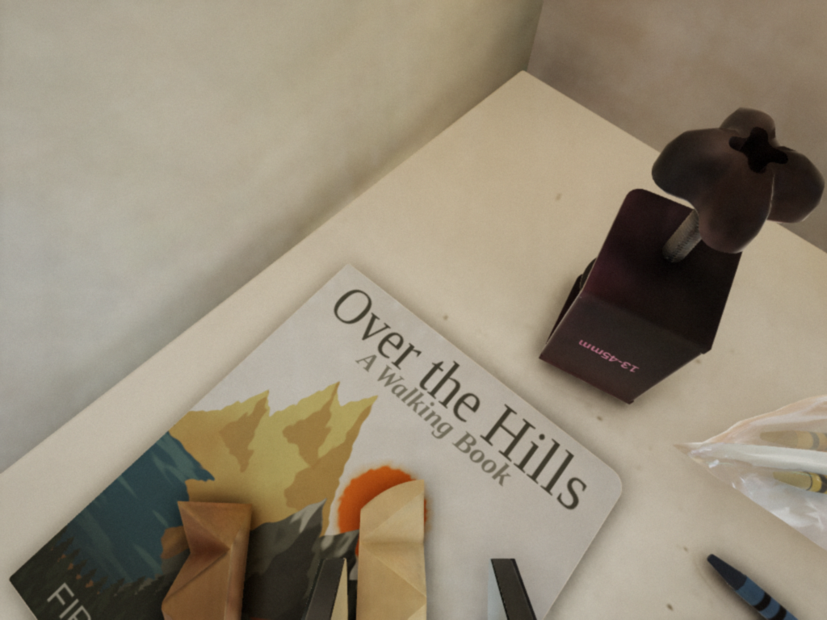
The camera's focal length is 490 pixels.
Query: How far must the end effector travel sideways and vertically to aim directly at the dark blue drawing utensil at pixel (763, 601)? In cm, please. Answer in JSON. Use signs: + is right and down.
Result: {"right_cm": 13.1, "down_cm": 3.2}
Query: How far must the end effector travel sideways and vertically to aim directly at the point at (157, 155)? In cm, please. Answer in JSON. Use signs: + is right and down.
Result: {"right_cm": -9.2, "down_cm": -13.4}
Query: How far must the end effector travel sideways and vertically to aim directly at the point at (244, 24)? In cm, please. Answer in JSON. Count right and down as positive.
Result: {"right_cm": -5.8, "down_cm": -17.6}
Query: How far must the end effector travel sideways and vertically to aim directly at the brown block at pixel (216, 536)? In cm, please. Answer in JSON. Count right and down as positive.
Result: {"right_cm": -6.9, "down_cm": -0.3}
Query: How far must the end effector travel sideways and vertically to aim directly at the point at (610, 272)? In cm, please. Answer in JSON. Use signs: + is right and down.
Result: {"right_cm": 7.0, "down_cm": -9.3}
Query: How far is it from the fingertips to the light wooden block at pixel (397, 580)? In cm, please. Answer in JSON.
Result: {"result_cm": 1.9}
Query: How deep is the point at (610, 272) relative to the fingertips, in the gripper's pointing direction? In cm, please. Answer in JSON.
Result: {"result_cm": 3.8}
